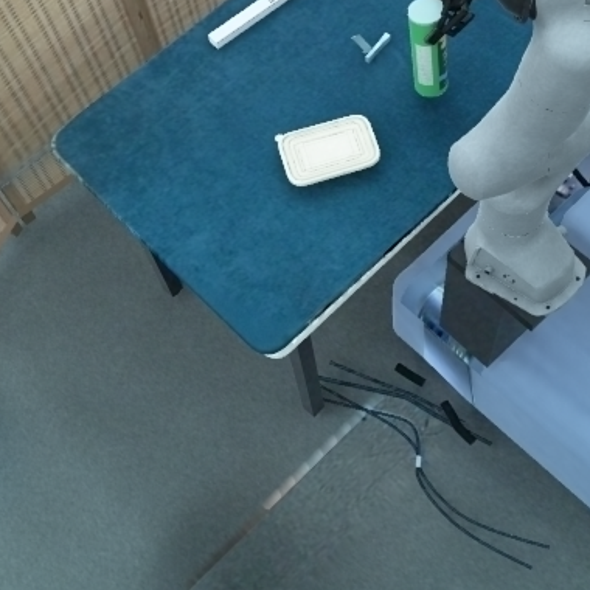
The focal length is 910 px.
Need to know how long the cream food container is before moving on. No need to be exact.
0.2 meters
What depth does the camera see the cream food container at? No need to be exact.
1.8 meters
